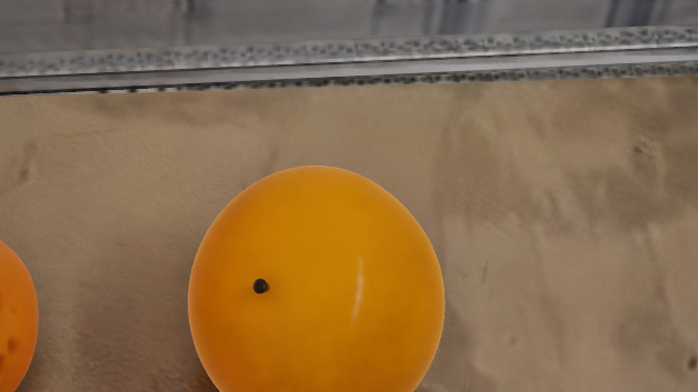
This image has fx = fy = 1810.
* **the yellow-orange round fruit at (328, 288) depth estimate:** 49.8 cm
* **point (361, 173) depth value:** 61.1 cm
* **point (123, 303) z-depth:** 57.4 cm
* **point (280, 360) camera distance:** 50.1 cm
* **more remote of point (300, 247) and point (415, 92):** point (415, 92)
* **point (201, 224) distance from viewpoint:** 59.4 cm
